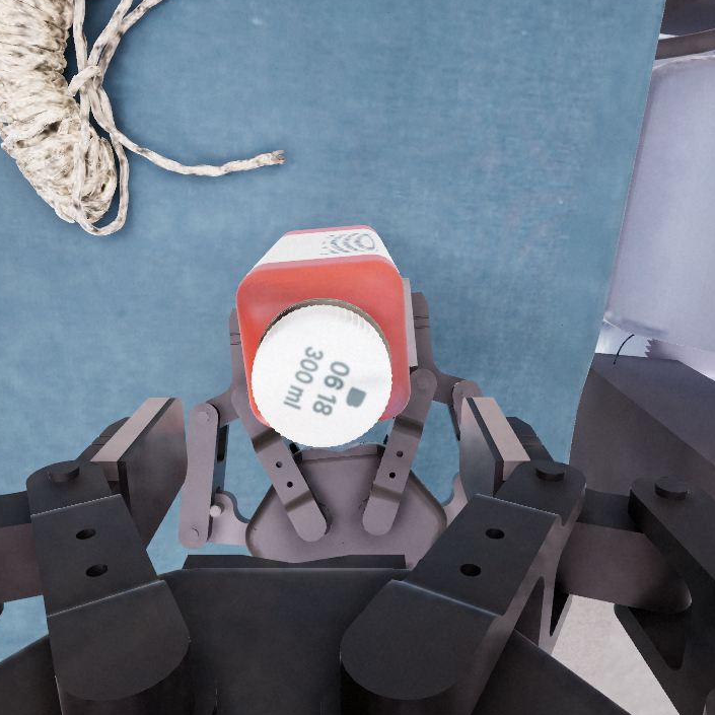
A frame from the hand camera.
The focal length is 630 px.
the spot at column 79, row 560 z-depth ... 0.078 m
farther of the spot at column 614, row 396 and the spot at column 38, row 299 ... The spot at column 614, row 396
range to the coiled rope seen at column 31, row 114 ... 0.334 m
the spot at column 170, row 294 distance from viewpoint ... 0.400 m
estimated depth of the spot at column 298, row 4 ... 0.355 m
